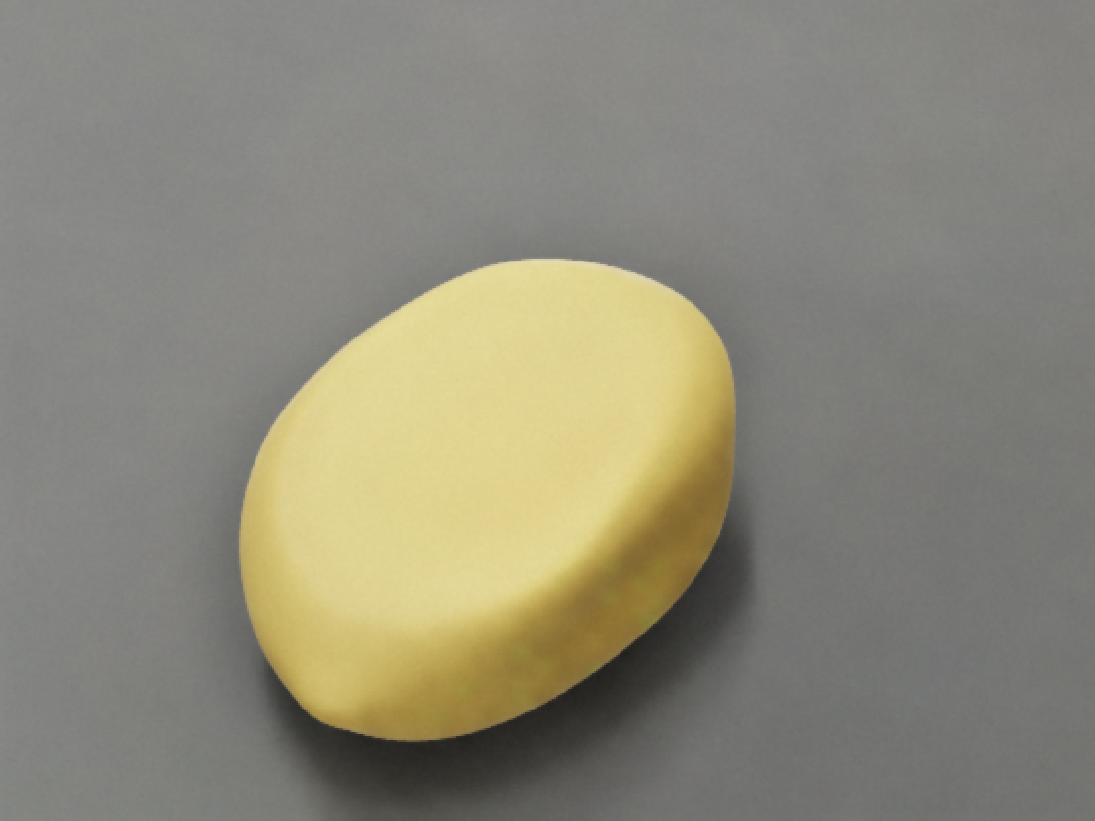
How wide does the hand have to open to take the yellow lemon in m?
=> 0.076 metres
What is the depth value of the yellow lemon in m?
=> 0.428 metres
